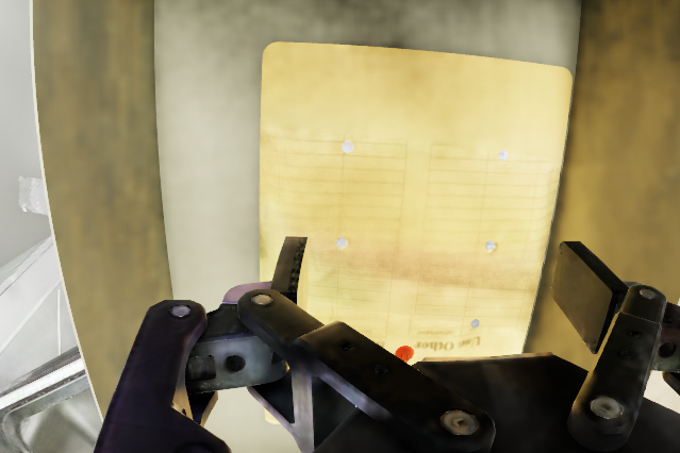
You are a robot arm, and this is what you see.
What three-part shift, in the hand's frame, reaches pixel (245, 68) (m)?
0.102 left, then 0.050 up, then 0.201 forward

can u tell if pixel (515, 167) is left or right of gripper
right

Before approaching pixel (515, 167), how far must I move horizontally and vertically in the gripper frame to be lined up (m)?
0.105 right, then 0.026 down

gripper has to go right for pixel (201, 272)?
Nope.

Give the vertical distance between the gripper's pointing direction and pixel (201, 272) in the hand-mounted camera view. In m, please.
0.114 down

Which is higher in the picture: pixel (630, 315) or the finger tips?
The finger tips.

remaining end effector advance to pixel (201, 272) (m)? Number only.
0.200

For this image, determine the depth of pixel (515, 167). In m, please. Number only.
0.376

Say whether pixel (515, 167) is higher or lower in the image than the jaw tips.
Higher.

